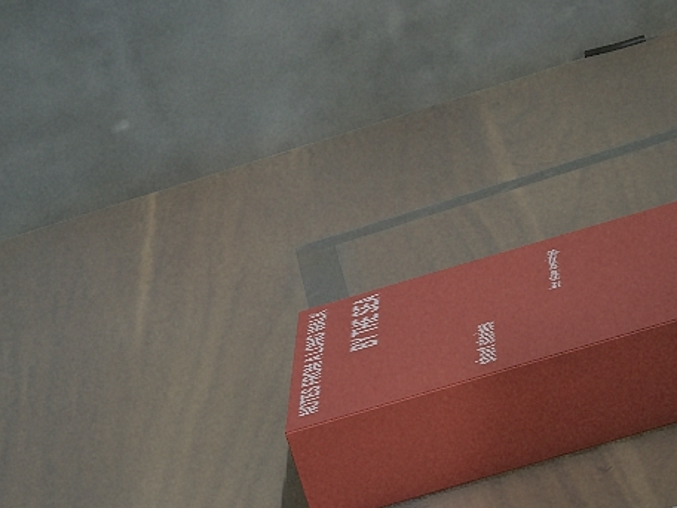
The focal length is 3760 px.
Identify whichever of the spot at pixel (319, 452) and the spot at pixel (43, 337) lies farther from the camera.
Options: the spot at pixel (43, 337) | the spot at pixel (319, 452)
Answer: the spot at pixel (43, 337)
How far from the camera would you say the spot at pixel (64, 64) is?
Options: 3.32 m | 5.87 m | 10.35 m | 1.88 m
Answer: 1.88 m
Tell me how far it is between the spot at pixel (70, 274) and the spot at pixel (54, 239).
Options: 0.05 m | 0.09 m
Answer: 0.09 m
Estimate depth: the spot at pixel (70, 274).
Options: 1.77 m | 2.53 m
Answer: 1.77 m
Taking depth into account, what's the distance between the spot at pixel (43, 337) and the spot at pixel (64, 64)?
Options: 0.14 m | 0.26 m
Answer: 0.26 m
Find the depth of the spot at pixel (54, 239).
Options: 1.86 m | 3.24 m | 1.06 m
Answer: 1.86 m
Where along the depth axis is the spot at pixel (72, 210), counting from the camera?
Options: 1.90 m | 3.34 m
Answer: 1.90 m
